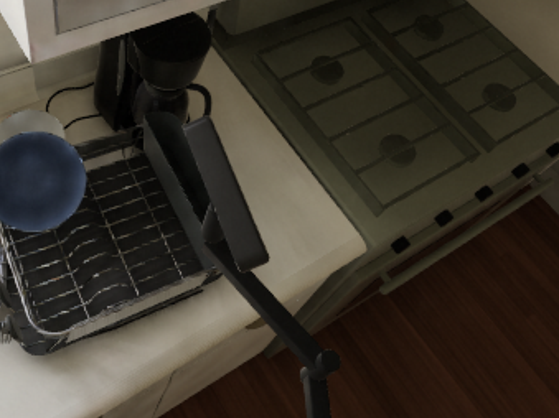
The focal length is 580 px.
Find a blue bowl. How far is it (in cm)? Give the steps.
Location: (43, 165)
Edge pixels: (33, 131), (33, 232)
Size in pixels = 232 − 131 = 101 px
Real size ≈ 17.1 cm
Depth = focal length × real size ÷ size in pixels = 580 × 17.1 ÷ 101 = 98.2 cm
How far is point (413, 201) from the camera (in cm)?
124.7
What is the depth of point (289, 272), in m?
1.12
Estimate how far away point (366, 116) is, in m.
1.36
